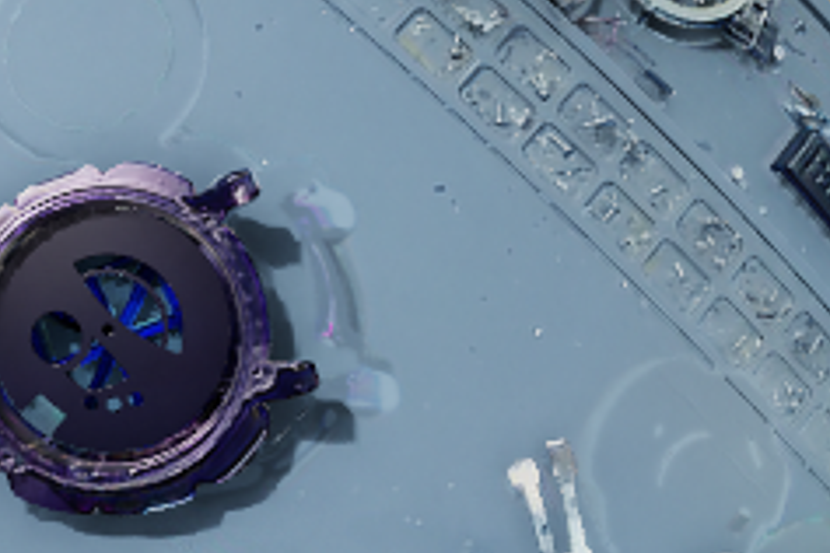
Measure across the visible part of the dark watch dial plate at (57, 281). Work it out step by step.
Physical size ≈ 3.8 cm
Edges: (110, 206), (110, 450)
Size in the image = 450 - 206 = 244 px
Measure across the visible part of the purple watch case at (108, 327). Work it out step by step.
Physical size ≈ 5.4 cm
Edges: (58, 175), (168, 506)
Size in the image = sqrt((168 - 58)^2 + (506 - 175)^2) = 349 px
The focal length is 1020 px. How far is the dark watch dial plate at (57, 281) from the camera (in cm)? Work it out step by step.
Depth = focal length * physical size / size in the image = 1020 * 3.8 / 244 = 15.9 cm
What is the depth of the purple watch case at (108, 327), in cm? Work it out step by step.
Depth = focal length * physical size / size in the image = 1020 * 5.4 / 349 = 15.8 cm
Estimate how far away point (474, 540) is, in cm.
17.1
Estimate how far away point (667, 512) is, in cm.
17.2
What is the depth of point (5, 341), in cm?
15.5
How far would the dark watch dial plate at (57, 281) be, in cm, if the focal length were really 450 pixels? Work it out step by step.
Depth = focal length * physical size / size in the image = 450 * 3.8 / 244 = 7.0 cm
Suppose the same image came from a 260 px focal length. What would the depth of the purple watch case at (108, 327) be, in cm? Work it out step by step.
Depth = focal length * physical size / size in the image = 260 * 5.4 / 349 = 4.0 cm
